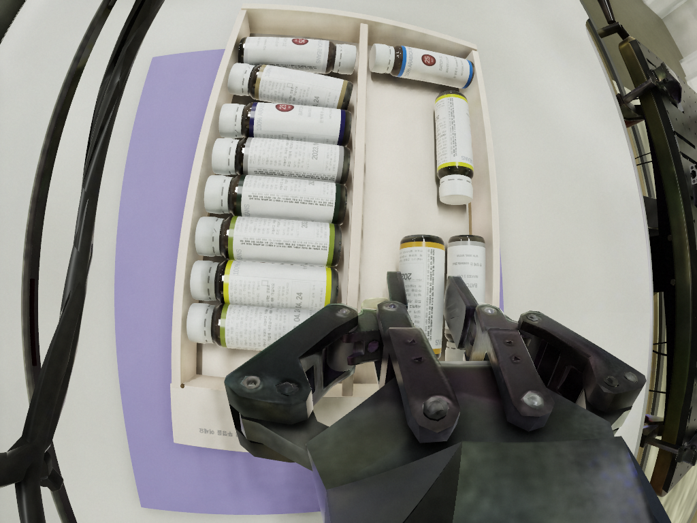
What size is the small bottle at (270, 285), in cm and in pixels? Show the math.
Physical span ≈ 6.3 cm
Opposite edges: (215, 281), (338, 290)
Span in the image = √((338 − 215)² + (290 − 281)²) = 123 px
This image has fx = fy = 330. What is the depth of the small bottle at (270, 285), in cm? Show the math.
Distance = focal length × physical span / span in the image = 330 × 6.3 / 123 = 16.9 cm
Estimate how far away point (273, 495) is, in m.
0.172
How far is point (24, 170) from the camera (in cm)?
16.3
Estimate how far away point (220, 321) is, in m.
0.157
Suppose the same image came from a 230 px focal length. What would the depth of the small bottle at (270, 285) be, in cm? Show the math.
Distance = focal length × physical span / span in the image = 230 × 6.3 / 123 = 11.8 cm
